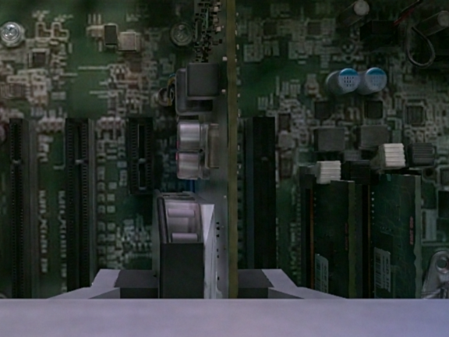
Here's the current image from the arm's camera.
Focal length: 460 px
> Estimate the camera's range to the green memory stick at (391,242). Measure in metres.
It's 0.144 metres away.
> Calculate the gripper-frame translation, excluding approach, that aligns the gripper with the green memory stick at (391,242). Measure in metres.
0.064 metres to the right and 0.008 metres up in the tool frame.
